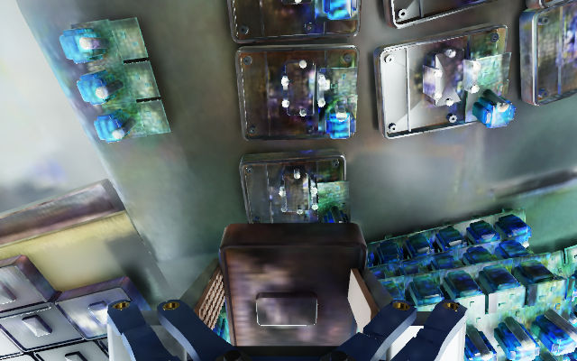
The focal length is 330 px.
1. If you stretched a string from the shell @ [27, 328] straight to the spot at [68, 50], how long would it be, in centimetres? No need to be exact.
38 cm.
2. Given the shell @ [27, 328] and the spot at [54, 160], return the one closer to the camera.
The shell @ [27, 328].
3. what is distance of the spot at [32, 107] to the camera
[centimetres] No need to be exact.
105 cm.
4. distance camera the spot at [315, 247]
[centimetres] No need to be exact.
16 cm.
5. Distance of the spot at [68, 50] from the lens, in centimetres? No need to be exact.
23 cm.
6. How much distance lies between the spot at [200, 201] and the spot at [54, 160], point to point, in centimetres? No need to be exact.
109 cm.
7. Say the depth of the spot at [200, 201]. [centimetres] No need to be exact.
33 cm.
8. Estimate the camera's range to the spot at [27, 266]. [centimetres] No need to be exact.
38 cm.
